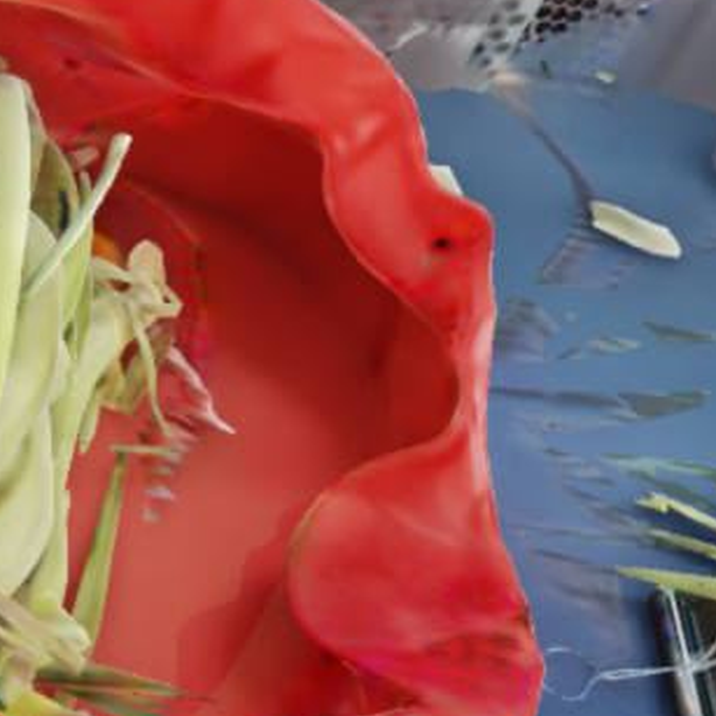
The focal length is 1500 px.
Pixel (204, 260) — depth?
24.5 in
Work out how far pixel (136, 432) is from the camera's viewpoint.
21.5 in
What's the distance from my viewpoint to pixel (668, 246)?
29.4 in
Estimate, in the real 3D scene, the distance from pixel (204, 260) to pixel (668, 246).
9.8 in
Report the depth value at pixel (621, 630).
22.8 in
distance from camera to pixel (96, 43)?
22.8 in
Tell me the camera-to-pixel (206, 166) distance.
24.7 in
